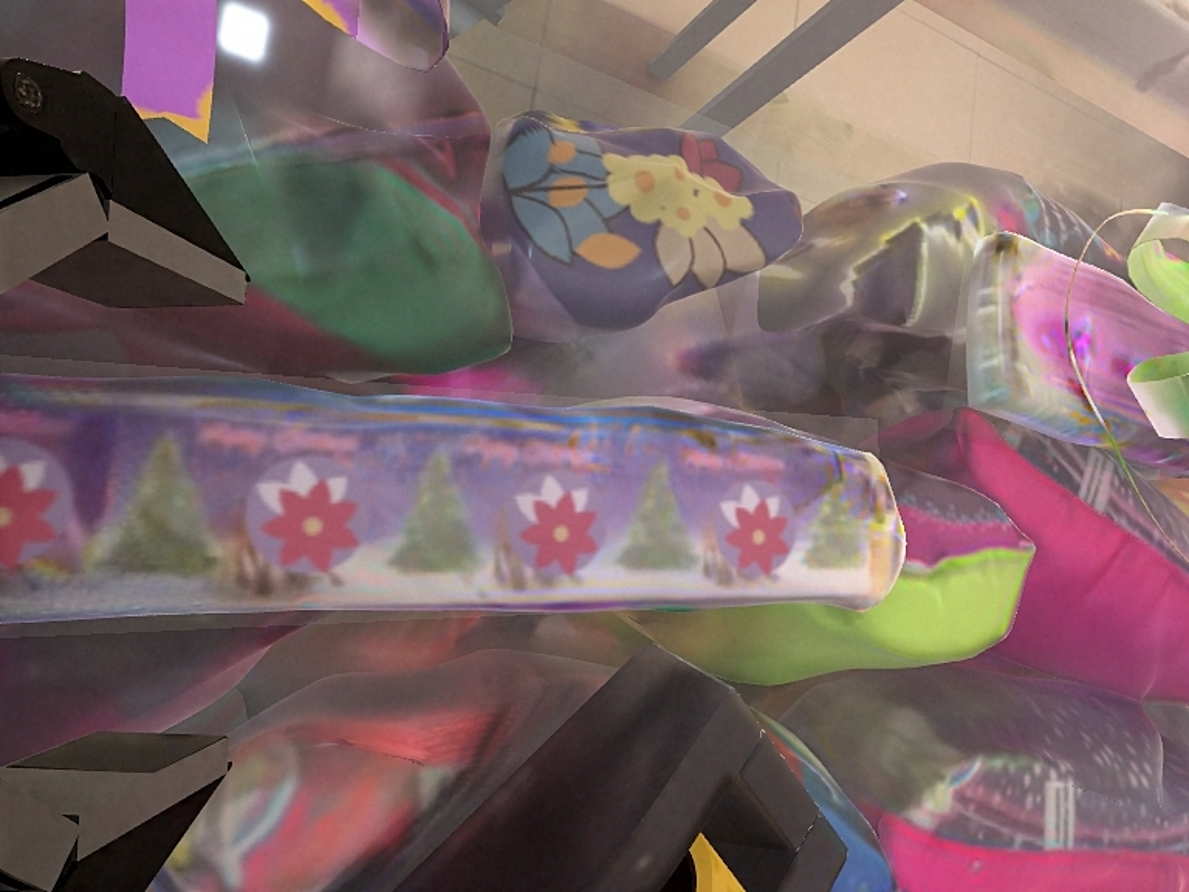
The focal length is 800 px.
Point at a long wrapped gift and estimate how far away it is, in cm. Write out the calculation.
Location: (695, 522)
Opposite edges: (452, 389), (452, 617)
Size in the image = 617 - 389 = 228 px
Real size ≈ 5.6 cm
Depth = focal length · real size / size in the image = 800 · 5.6 / 228 = 19.6 cm
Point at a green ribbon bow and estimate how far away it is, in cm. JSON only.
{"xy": [1152, 277], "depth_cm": 27.5}
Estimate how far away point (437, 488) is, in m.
0.183
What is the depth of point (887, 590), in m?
0.238
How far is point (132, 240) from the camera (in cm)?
11.9
